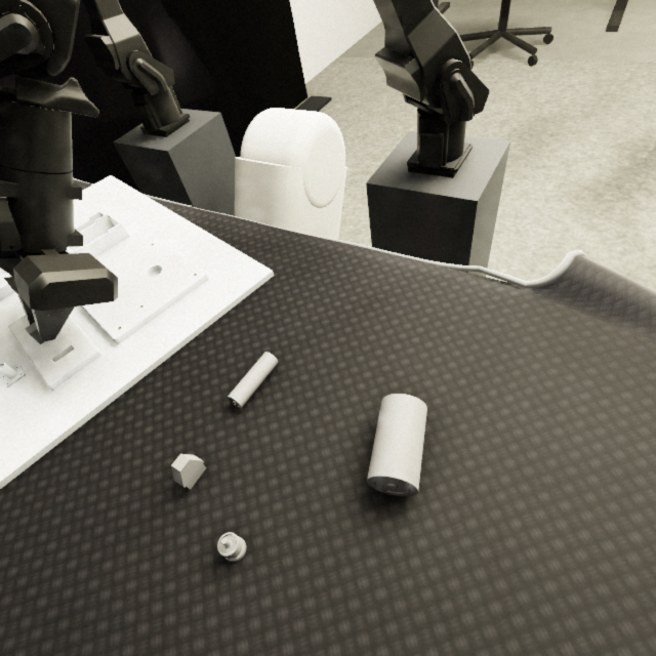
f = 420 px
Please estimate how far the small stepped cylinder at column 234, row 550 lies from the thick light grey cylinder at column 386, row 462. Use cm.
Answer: 10.8 cm.
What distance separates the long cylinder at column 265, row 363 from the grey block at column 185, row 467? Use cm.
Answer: 10.2 cm.
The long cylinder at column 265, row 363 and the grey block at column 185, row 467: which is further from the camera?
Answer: The long cylinder.
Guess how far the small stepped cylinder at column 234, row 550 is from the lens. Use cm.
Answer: 25.4 cm.
